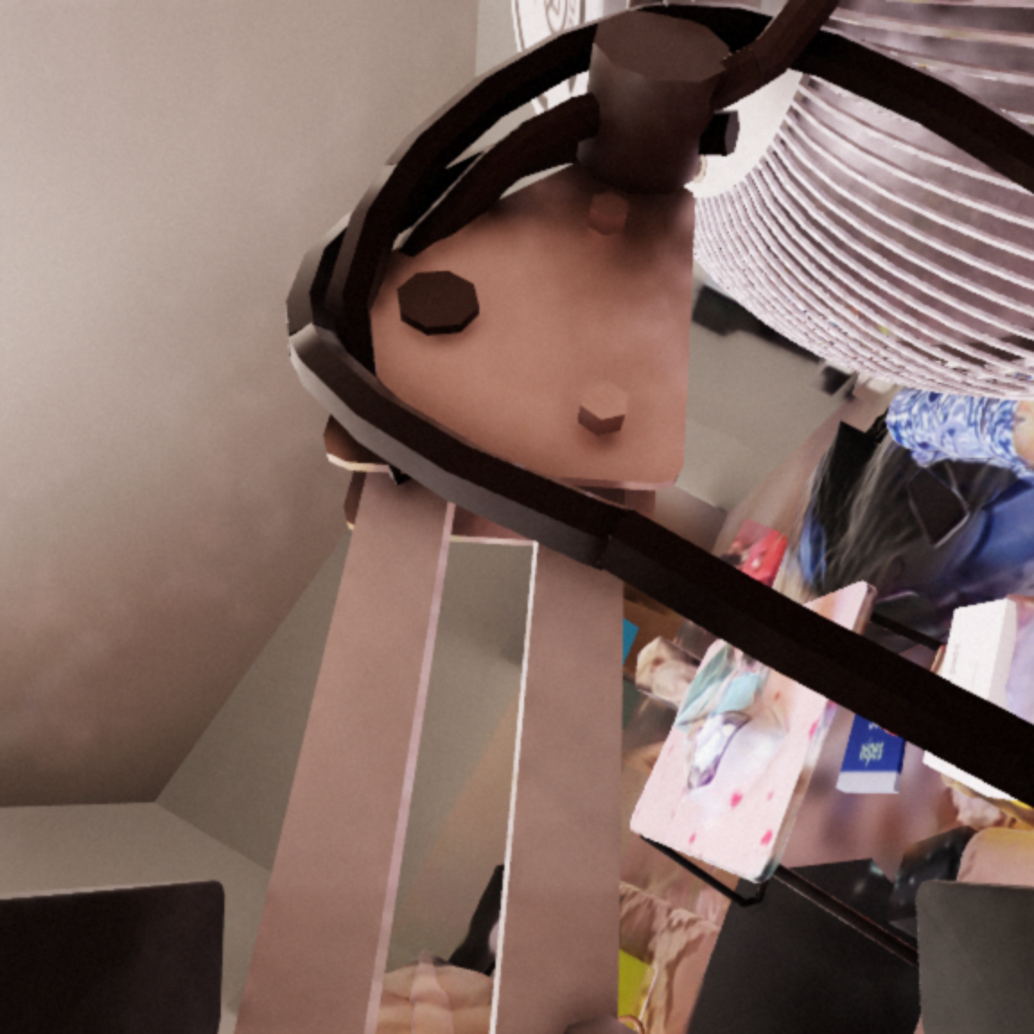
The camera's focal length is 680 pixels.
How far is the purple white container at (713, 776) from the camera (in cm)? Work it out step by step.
Actual size: about 16.3 cm
Edges: (689, 798), (768, 704)
Apparent size = sqrt((768 - 689)^2 + (798 - 704)^2) = 123 px
Distance from the camera = focal length * actual size / apparent size = 680 * 16.3 / 123 = 90.1 cm
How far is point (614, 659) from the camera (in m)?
0.065
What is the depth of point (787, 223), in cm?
13.7
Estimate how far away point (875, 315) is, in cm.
14.5
